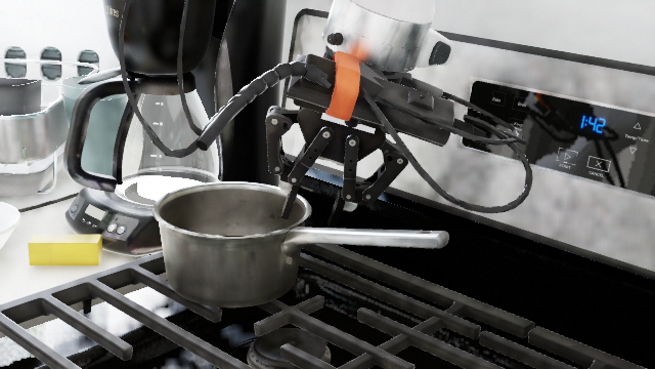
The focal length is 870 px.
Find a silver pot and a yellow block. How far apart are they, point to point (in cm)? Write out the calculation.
Silver pot: pixel (225, 268), depth ≈ 79.4 cm
Yellow block: pixel (59, 248), depth ≈ 97.5 cm
Difference across the image ≈ 20.7 cm
Depth difference = 97.5 − 79.4 = 18.1 cm
Straight-line distance = √(difference across the image² + depth difference²) = √(20.7² + 18.1²) = 27.5 cm
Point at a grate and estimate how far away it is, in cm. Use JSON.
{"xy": [463, 360], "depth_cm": 75.2}
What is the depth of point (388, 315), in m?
0.928
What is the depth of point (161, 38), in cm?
98.2
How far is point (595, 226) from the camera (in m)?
0.769
